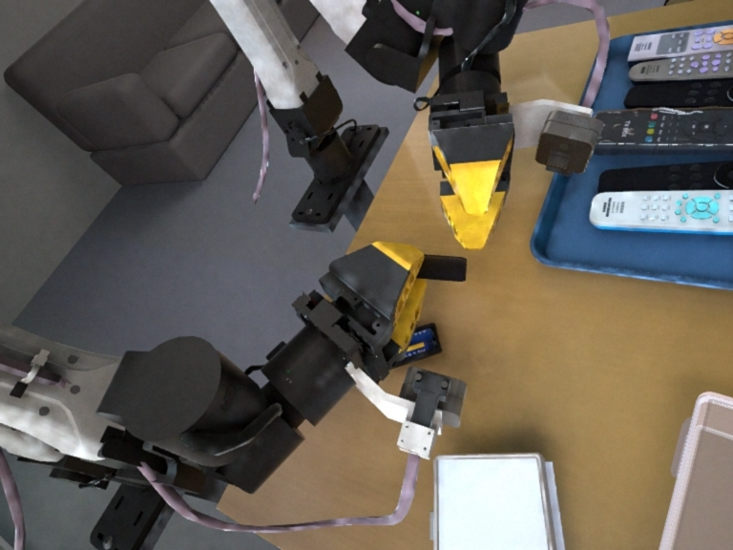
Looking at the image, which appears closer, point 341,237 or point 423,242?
point 423,242

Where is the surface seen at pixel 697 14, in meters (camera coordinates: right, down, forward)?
(0.426, -0.335, 0.571)

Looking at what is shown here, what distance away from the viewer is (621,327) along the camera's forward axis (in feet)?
1.28

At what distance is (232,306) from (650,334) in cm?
164.4

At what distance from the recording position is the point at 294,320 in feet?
5.33

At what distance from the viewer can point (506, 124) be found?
1.063 feet

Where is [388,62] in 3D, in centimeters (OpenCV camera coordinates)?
(2.1, -19.9, 41.5)

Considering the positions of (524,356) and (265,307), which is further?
(265,307)

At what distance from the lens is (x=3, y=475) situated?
377 millimetres

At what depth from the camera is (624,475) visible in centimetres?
33.0

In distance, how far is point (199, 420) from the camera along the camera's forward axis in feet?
0.71

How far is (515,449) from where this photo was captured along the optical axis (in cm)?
37.2

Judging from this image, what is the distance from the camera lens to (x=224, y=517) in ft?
4.24

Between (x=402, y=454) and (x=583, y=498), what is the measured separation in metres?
0.15

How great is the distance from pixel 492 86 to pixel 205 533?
4.627 feet

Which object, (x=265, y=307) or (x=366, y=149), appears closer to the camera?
(x=366, y=149)

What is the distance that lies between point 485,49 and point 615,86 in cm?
28.4
